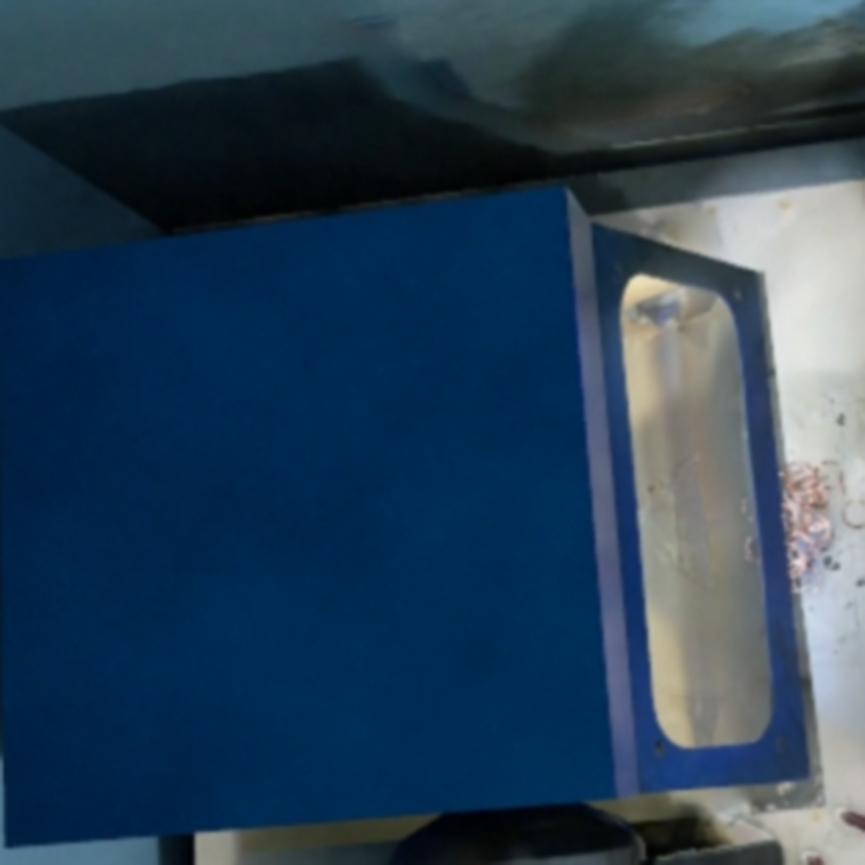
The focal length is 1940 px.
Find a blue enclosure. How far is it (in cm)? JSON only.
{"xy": [196, 540], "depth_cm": 105.3}
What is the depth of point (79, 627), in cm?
105.4
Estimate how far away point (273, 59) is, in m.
1.264
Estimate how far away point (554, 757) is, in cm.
99.4
